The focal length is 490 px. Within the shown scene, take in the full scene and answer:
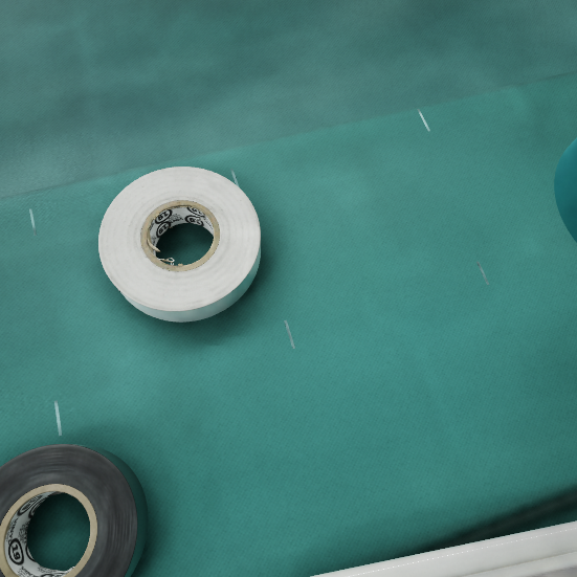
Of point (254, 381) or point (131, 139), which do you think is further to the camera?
point (131, 139)

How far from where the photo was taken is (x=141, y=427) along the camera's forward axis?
0.225 metres

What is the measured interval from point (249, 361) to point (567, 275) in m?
0.177

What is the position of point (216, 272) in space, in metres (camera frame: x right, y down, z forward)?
(-0.034, -0.007, 0.230)

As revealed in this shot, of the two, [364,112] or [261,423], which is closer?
[261,423]

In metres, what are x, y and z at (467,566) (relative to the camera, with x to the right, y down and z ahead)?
(0.068, 0.106, 0.185)

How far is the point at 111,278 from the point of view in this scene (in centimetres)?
22.6

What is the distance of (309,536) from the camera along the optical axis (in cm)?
21.3

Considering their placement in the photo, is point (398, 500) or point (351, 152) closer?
point (398, 500)

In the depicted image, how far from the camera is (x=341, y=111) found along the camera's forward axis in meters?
0.311

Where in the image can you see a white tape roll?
(203, 191)

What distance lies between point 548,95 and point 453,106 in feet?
0.208

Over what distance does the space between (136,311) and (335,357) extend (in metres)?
0.100

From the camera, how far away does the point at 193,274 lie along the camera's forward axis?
9.00 inches

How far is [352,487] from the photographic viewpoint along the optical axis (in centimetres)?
22.0

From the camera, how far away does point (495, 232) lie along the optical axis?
266mm

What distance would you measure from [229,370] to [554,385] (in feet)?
0.529

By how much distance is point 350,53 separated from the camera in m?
0.326
